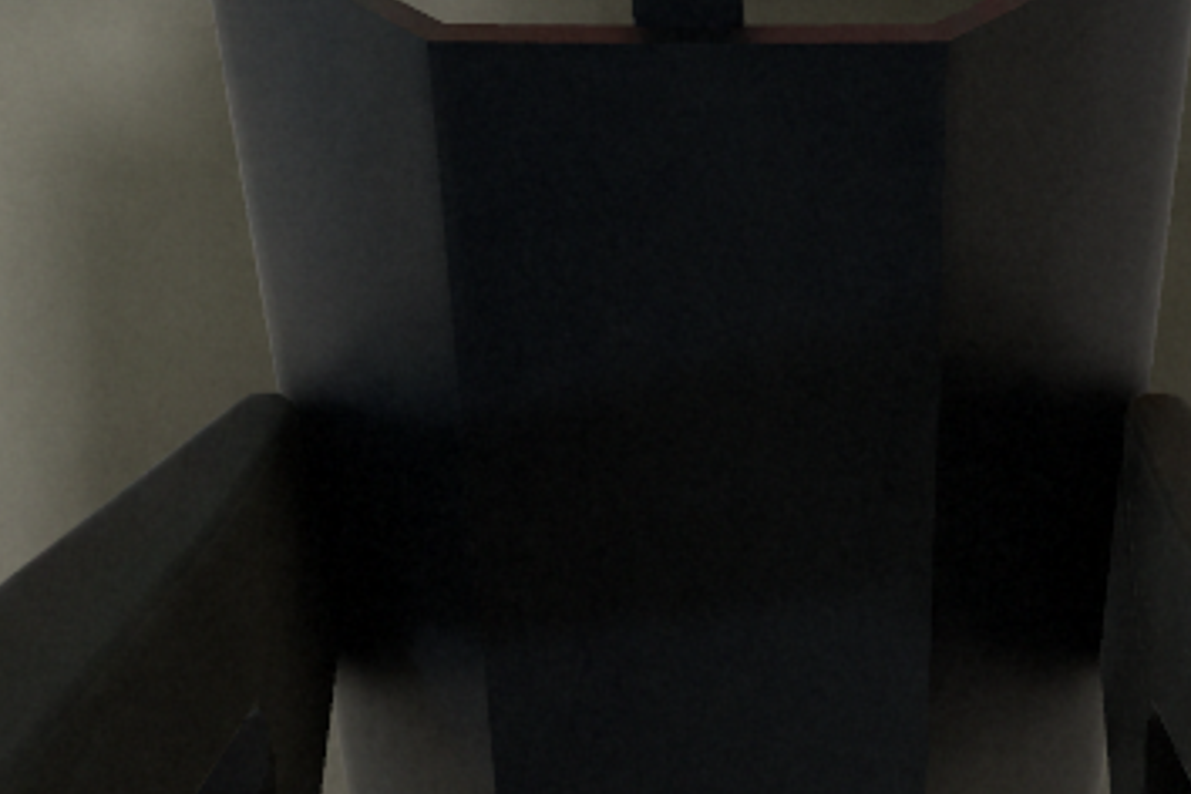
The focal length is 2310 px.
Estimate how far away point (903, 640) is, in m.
0.097
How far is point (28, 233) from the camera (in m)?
0.167
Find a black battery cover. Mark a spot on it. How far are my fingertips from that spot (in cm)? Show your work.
Where the fingertips would meet: at (717, 498), depth ≈ 11.0 cm
Black battery cover: at (809, 607), depth ≈ 9.6 cm
Forward = object depth − fingertip depth = 9.6 − 11.0 = -1.4 cm
Right of the fingertips ≈ 0.4 cm
Down from the fingertips ≈ 0.3 cm
Distance = √(forward² + right² + down²) = √((-1.4)² + 0.4² + 0.3²) = 1.5 cm
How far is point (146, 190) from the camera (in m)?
0.167
